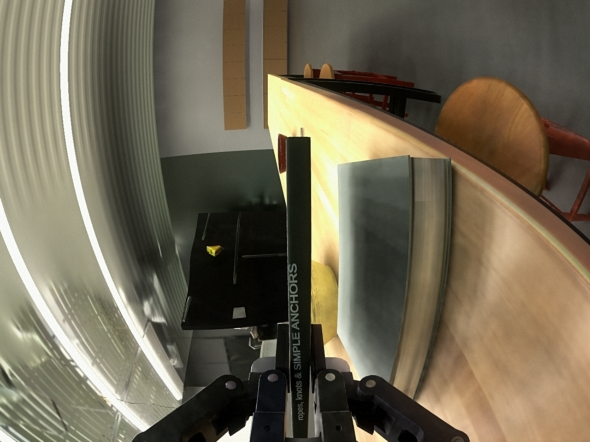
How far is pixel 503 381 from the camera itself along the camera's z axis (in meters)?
0.090

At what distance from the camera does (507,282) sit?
101 mm

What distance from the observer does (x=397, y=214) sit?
0.156 meters

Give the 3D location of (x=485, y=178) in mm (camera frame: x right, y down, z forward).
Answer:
(119, -27, 128)

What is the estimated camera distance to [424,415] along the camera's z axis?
0.072 metres

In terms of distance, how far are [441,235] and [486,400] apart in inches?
4.52

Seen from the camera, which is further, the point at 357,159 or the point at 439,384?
the point at 357,159

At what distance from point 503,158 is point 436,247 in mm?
381

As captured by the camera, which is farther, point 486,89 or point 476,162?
point 486,89

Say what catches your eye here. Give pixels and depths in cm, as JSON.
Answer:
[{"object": "thick book", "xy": [414, 222], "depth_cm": 14.5}, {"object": "thin dark book", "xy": [300, 409], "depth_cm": 11.8}]

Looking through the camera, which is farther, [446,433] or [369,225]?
[369,225]

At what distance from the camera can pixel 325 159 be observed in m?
0.462

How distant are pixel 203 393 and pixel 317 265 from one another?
0.373m

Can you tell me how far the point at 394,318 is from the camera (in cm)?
16.3

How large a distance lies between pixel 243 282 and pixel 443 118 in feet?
5.445

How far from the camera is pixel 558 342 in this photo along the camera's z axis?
0.203 ft

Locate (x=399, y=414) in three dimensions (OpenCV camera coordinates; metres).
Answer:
(0.042, 0.077, 0.076)

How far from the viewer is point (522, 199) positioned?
0.108 meters
